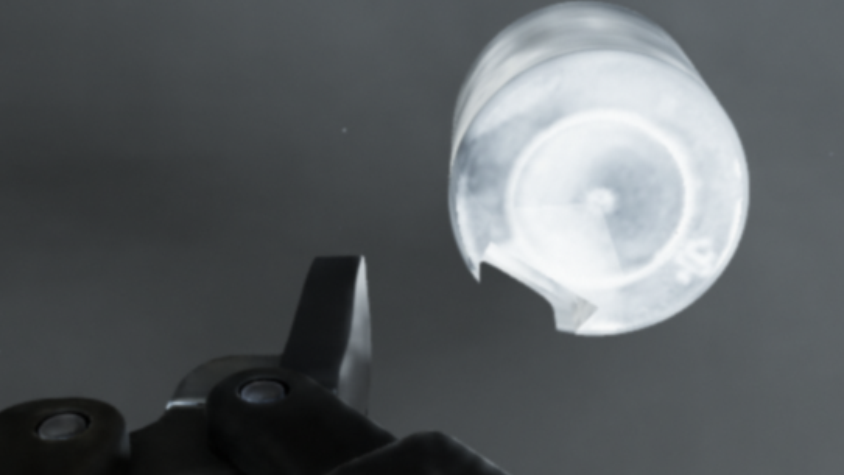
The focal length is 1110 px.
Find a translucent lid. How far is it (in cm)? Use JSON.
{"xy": [631, 181], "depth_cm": 21.1}
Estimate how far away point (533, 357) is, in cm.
28.3
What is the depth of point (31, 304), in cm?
27.9
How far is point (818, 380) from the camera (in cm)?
28.4
